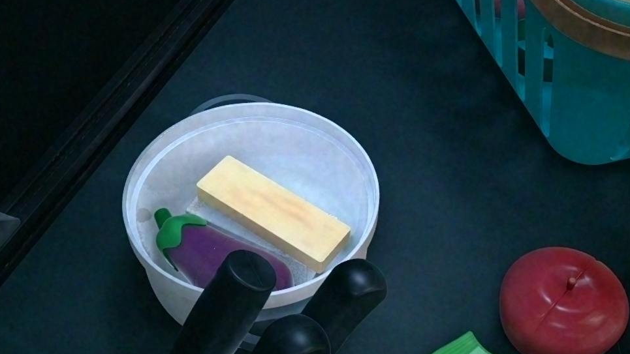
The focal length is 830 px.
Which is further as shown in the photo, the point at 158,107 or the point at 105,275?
the point at 158,107

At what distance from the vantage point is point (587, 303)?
13.92 inches

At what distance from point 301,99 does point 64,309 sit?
0.188m

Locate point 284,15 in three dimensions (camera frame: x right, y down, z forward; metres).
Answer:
(-0.020, -0.109, 0.554)

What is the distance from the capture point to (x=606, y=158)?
0.449m

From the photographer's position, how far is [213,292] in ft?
0.668

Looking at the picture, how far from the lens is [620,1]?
34.8 centimetres

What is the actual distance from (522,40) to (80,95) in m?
0.276

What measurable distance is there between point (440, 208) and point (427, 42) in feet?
0.459

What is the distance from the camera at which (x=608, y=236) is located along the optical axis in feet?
1.409

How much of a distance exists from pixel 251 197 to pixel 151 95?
13.2 cm

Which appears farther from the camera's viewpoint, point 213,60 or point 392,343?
point 213,60

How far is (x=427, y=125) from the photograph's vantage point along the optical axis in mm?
484

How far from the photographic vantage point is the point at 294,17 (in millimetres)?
552

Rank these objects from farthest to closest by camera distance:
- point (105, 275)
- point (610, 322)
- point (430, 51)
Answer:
point (430, 51) → point (105, 275) → point (610, 322)

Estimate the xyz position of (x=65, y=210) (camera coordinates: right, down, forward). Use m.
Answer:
(-0.134, 0.018, 0.441)

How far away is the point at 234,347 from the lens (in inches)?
8.34
